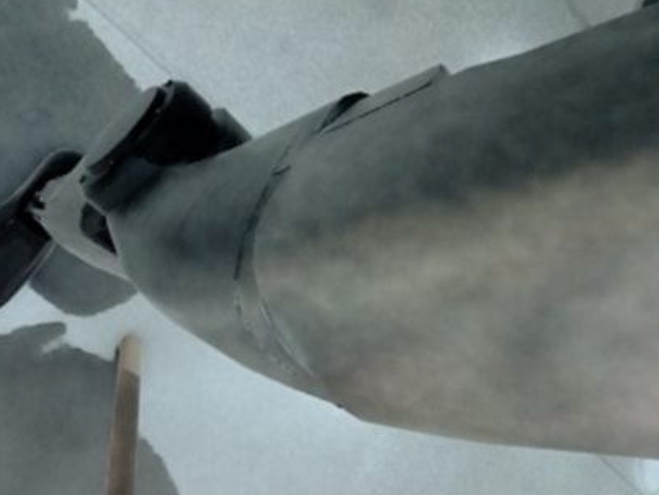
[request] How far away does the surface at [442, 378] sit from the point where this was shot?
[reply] Looking through the camera, the surface at [442, 378] is about 5.7 inches away.
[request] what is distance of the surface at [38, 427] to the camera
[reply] The surface at [38, 427] has a depth from the camera of 26.0 inches.
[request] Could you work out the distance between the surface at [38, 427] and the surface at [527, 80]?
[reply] The direct distance between the surface at [38, 427] and the surface at [527, 80] works out to 26.9 inches.
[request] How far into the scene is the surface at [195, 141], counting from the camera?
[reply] The camera sees the surface at [195, 141] at a depth of 12.7 inches.
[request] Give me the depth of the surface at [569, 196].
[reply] The estimated depth of the surface at [569, 196] from the camera is 4.2 inches.
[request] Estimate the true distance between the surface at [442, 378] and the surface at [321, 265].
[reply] The 3D distance between the surface at [442, 378] and the surface at [321, 265] comes to 1.5 inches.
